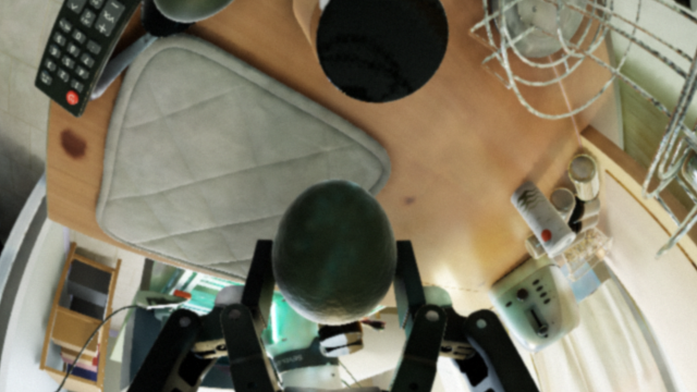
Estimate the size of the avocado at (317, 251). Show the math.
Actual size ≈ 5.2 cm
Opposite edges: (272, 251), (396, 251)
Size in the image = 396 - 272 = 124 px
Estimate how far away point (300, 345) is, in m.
0.464
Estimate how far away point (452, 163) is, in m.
0.259
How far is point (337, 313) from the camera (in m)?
0.113
